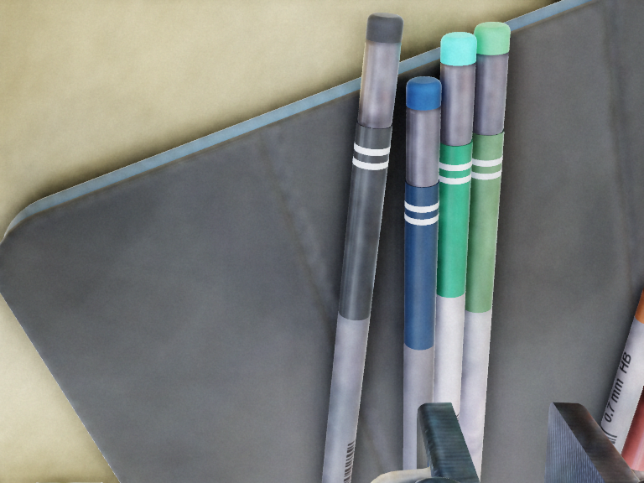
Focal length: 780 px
### Give me the range from the camera to the blue pencil at x=414, y=371.
That's 7.4 in.

### Need depth of the black pencil at x=334, y=468 from the camera.
7.7 in or so.

### i need the depth for the surface at x=385, y=397
Somewhere near 7.8 in.

### Work out whether the surface at x=620, y=284 or the surface at x=59, y=240 is the more distant one.
The surface at x=620, y=284, it's more distant.

